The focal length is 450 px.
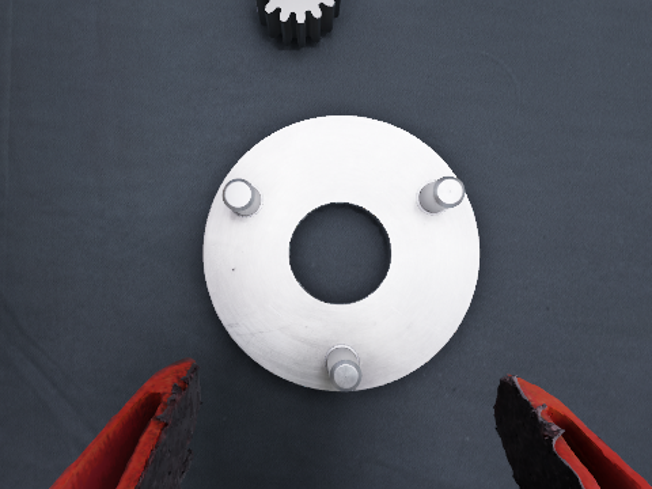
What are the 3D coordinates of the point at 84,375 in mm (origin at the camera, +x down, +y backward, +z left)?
(69, -226, 127)

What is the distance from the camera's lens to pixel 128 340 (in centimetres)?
22.7

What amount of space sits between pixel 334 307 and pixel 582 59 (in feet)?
0.581

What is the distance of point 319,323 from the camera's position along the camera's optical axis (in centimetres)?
22.3

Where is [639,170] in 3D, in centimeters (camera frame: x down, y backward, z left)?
(-3.7, -23.7, -15.7)

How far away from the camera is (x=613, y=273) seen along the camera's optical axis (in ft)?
0.776

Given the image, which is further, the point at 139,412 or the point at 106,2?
the point at 106,2

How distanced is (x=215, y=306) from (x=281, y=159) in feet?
0.264

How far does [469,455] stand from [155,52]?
0.864ft

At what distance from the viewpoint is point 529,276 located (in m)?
0.235

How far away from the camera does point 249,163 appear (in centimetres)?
22.2

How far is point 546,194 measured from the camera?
9.27 inches

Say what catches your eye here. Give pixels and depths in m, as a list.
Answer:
- silver carrier plate [246, 227]: 0.222 m

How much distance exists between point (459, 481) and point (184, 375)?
19.9 cm

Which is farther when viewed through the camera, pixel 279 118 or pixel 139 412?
pixel 279 118

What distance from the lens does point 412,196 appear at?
0.225m

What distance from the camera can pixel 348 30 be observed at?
232 mm

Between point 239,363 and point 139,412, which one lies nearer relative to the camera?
point 139,412
